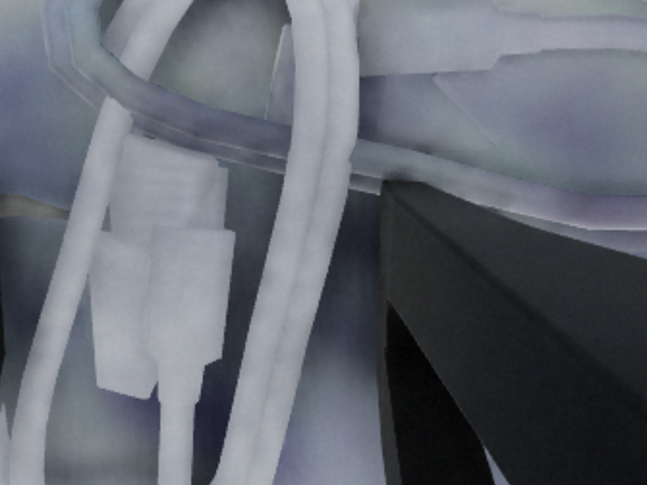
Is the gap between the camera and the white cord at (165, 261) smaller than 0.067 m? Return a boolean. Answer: false
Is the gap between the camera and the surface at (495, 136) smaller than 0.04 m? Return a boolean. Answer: false
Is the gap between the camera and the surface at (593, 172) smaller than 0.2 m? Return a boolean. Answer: true
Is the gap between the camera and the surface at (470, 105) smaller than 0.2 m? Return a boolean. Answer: true
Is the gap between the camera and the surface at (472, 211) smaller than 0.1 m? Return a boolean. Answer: true
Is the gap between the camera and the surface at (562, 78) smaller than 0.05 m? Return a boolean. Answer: false
